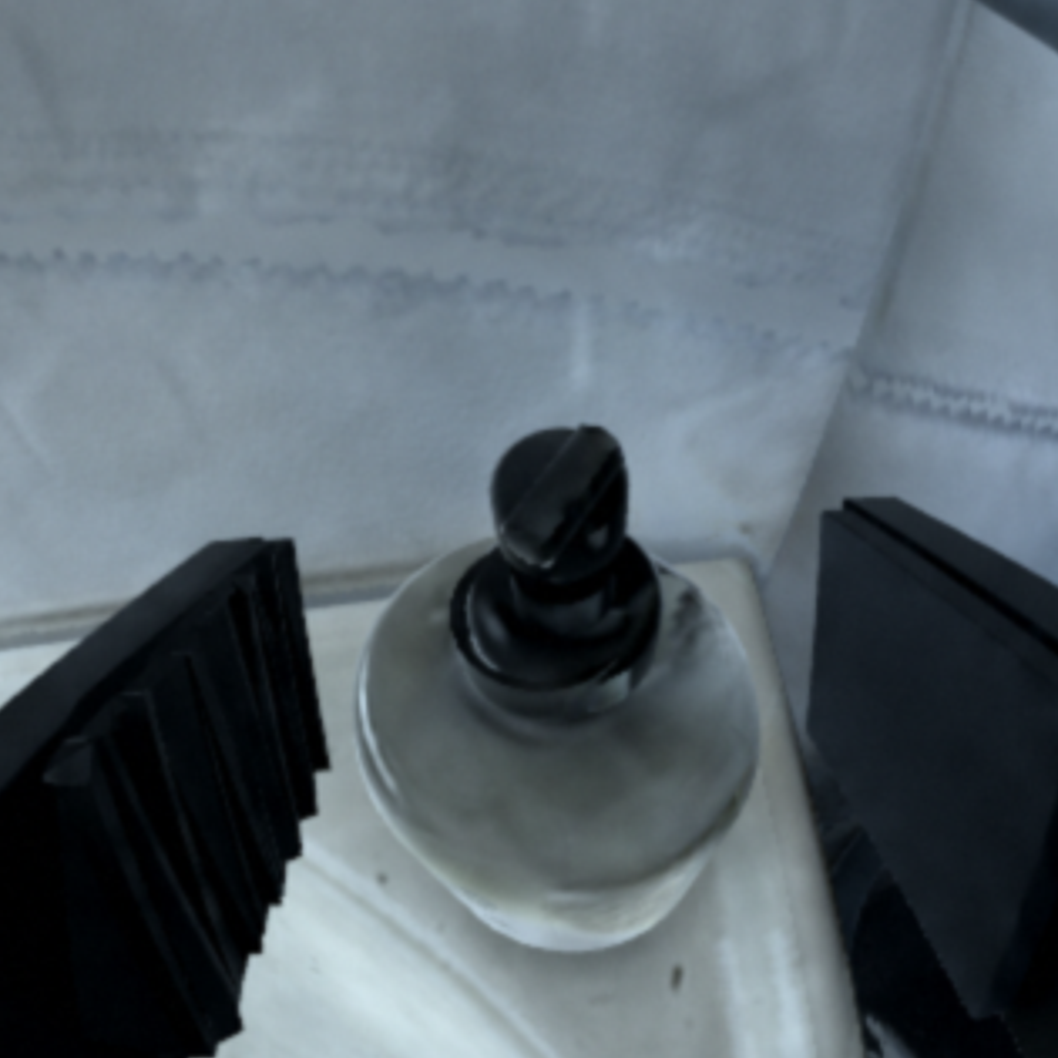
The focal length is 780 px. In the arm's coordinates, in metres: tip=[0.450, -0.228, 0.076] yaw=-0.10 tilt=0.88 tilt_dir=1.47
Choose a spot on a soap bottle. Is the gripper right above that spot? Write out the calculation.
Soap bottle: at (492, 824)
Spot straight below the gripper: (565, 743)
Offset right in the image: about -0.012 m
Offset up in the image: about -0.009 m
Image right, in the arm's axes = (cos(yaw), sin(yaw)) = (cos(-0.10), sin(-0.10)) = (0.995, -0.100)
Image up, in the arm's axes = (-sin(yaw), cos(yaw)) = (0.100, 0.995)
Move = offset right * image right + offset up * image up = -0.012 * (0.995, -0.100) + (-0.009) * (0.100, 0.995) = (-0.013, -0.008) m
Target = tip + move = (0.450, -0.228) + (-0.013, -0.008) = (0.437, -0.236) m
Length of the move = sqrt((-0.013)^2 + (-0.008)^2) = 0.015 m
Lined up (within 0.02 m)? 0.015 < 0.02, so yes
